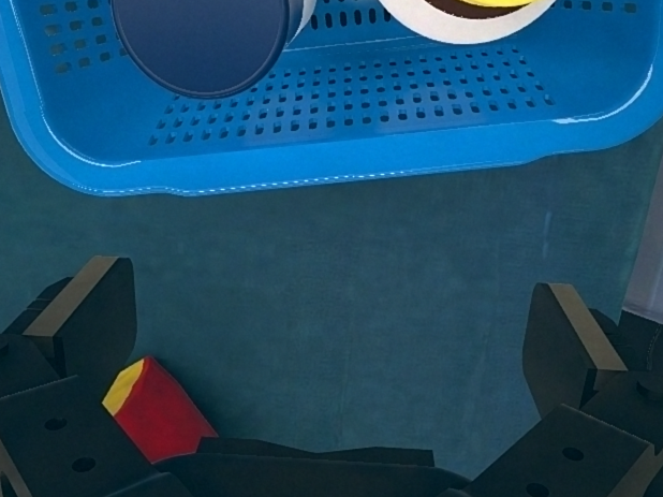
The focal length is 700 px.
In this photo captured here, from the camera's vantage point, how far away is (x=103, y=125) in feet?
1.014

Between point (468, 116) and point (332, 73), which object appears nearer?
point (468, 116)

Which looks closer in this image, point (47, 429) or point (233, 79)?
point (47, 429)

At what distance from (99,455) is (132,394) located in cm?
34.5

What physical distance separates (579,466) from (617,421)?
21 mm

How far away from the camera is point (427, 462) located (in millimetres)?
91

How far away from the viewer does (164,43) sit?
0.656 ft

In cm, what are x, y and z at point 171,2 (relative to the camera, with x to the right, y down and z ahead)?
(-4.4, -6.8, 19.6)

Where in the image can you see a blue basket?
(84, 136)

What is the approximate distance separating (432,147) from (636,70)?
8.5 centimetres

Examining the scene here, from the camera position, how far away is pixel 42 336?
0.375 ft

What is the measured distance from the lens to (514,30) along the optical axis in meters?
0.205

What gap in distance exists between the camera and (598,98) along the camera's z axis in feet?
0.929

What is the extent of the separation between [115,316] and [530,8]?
135 mm

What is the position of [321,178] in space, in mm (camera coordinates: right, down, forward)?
(-4, -28, 288)

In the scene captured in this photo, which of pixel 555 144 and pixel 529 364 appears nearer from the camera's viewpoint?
pixel 529 364

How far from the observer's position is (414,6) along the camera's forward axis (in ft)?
0.636

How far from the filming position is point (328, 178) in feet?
0.944
